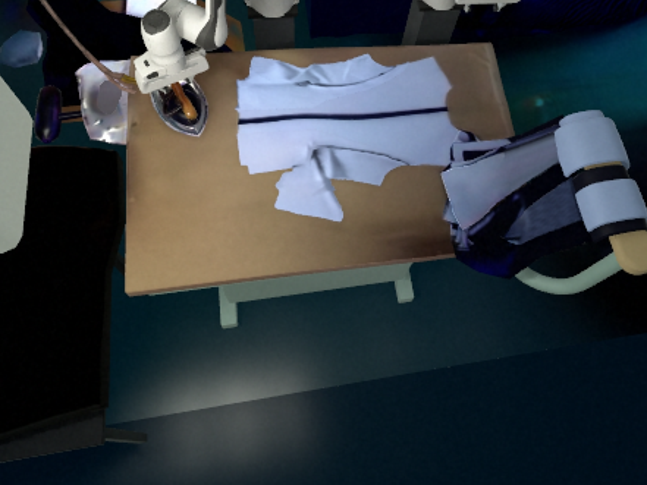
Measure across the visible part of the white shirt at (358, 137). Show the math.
Real size ≈ 69.5 cm
Edge pixels: (237, 140), (455, 135)
Size in the image = √((455 - 237)² + (140 - 135)²) = 218 px
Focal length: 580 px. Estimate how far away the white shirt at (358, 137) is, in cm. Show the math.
Depth = focal length · real size / size in the image = 580 · 69.5 / 218 = 184.9 cm
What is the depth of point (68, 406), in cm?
144.5
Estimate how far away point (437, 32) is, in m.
2.230
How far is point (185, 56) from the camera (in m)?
1.615
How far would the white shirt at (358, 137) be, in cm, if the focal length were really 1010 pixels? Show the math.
Depth = focal length · real size / size in the image = 1010 · 69.5 / 218 = 322.0 cm
